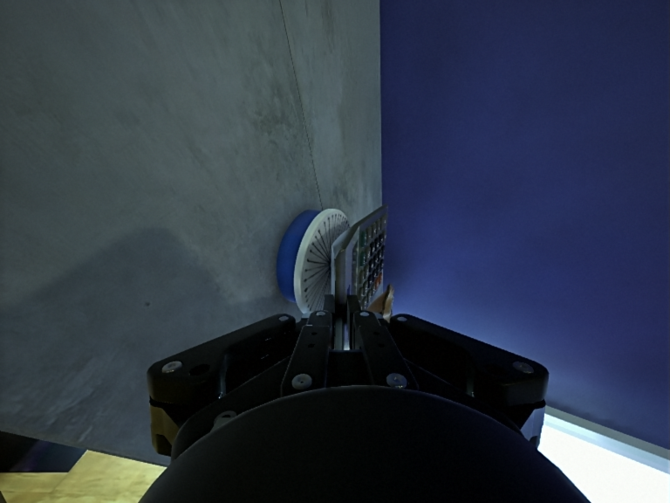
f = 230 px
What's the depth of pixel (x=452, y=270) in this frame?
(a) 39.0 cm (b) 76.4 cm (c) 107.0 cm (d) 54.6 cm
d
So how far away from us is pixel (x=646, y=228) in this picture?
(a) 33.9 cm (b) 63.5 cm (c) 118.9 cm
a
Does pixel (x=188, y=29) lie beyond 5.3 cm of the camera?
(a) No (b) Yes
b
